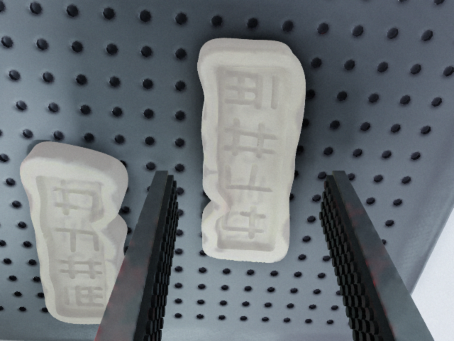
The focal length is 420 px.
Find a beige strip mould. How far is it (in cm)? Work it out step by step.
Location: (255, 172)
Edges: (203, 150), (296, 150)
Apparent size = 296 - 203 = 93 px
Physical size ~ 3.7 cm
Distance = focal length * physical size / apparent size = 420 * 3.7 / 93 = 16.7 cm
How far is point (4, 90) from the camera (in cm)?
16.7
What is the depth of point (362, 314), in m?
0.108
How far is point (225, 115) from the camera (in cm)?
16.4
